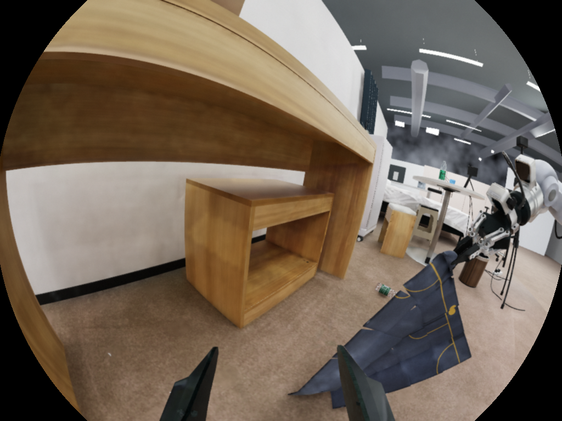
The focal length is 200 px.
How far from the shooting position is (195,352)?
47.5cm

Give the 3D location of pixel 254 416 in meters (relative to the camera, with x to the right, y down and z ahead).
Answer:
(-0.069, 0.532, 0.305)

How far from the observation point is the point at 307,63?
4.222ft

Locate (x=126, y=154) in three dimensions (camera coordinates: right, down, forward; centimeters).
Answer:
(-39.6, -14.4, 38.3)

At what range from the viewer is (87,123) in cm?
26.9

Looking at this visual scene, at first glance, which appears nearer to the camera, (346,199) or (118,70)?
(118,70)

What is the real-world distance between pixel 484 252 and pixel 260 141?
0.791 metres

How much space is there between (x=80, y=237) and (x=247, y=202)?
0.696 meters

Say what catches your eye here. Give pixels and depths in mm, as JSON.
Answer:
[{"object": "denim trousers", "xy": [432, 343], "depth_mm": 264}, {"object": "stool", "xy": [394, 236], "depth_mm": 1476}, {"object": "wooden furniture", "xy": [304, 212], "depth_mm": 764}]

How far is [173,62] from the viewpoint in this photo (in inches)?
5.23

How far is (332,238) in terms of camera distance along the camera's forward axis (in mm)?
1099

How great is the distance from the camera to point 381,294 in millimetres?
942

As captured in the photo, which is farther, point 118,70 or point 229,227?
point 229,227

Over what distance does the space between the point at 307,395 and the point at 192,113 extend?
2.955 ft

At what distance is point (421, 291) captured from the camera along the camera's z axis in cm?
25.9

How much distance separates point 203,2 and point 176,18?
4.1 centimetres

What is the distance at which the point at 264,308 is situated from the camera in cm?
73.0

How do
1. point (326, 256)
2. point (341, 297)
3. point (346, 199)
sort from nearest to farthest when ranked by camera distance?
point (341, 297) → point (346, 199) → point (326, 256)
